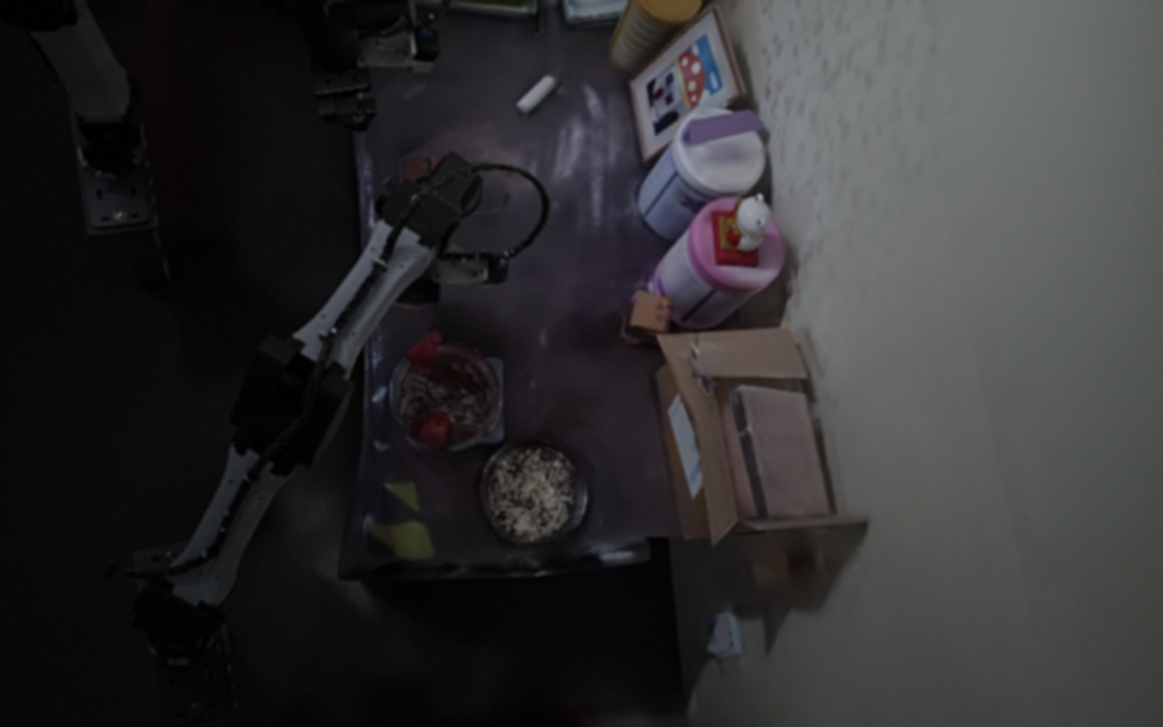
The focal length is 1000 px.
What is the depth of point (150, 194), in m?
1.314
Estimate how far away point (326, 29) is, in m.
1.052
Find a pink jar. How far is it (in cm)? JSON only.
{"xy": [685, 285], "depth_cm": 137.8}
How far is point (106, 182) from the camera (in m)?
1.293
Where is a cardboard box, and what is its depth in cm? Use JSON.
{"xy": [703, 509], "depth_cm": 130.3}
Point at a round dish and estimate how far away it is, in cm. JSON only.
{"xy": [539, 517], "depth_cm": 131.9}
